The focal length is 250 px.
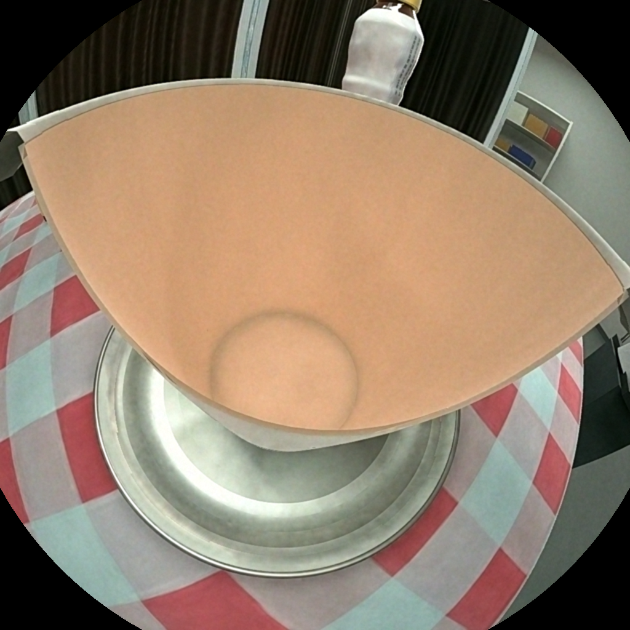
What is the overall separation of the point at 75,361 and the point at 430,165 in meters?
0.15

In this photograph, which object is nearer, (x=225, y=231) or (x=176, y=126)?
(x=176, y=126)

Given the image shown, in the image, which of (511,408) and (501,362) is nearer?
(501,362)

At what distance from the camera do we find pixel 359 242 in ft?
0.23

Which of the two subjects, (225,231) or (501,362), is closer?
(501,362)

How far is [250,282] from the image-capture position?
82 mm

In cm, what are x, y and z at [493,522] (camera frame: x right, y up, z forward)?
(7.9, -9.2, 6.1)

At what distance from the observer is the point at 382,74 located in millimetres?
131

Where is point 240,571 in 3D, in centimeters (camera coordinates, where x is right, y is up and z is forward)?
(-1.9, -6.7, 3.7)

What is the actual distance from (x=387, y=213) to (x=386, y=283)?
0.02 m

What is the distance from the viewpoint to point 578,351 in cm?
14.9

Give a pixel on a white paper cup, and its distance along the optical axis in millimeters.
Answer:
[441, 276], 51 millimeters

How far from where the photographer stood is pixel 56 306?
0.273 feet

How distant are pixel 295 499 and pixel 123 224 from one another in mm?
85

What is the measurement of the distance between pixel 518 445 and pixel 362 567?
99 mm

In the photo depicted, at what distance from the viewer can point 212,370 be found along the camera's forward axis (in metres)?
0.08

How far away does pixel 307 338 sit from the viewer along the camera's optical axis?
0.10 m

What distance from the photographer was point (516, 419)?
0.312ft
